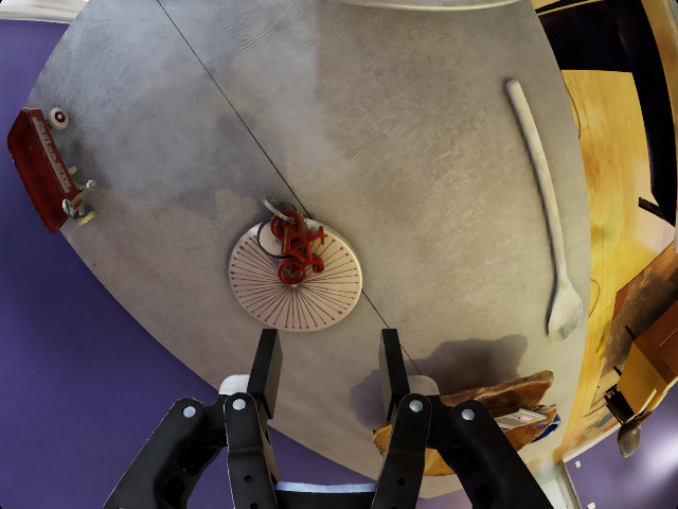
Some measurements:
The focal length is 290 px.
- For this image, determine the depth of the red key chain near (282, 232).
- Around 18.8cm
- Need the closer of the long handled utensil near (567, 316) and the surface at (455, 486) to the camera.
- The long handled utensil near (567, 316)
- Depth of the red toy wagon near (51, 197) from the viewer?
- Around 15.3cm
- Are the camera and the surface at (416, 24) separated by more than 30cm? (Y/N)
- N
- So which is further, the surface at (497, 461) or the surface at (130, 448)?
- The surface at (130, 448)
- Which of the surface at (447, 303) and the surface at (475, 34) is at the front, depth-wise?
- The surface at (475, 34)
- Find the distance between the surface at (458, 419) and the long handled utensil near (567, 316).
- Around 28.0cm
